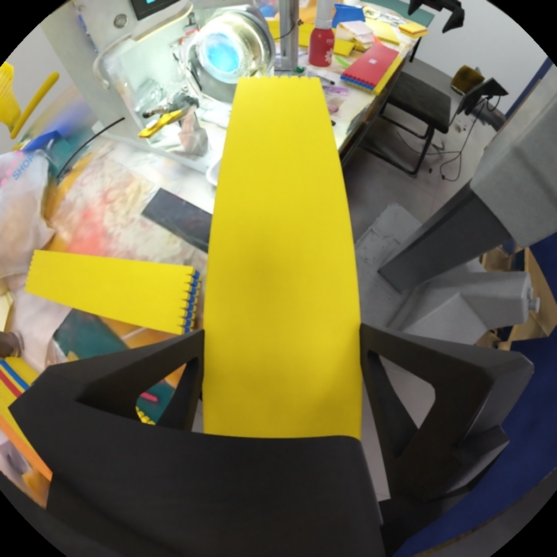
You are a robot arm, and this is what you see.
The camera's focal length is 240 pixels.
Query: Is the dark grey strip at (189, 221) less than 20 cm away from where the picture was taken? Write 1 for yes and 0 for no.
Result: 0
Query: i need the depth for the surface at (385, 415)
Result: 7.5 cm
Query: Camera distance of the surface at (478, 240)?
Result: 36.3 cm
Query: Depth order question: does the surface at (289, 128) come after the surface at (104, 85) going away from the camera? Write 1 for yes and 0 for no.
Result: 0
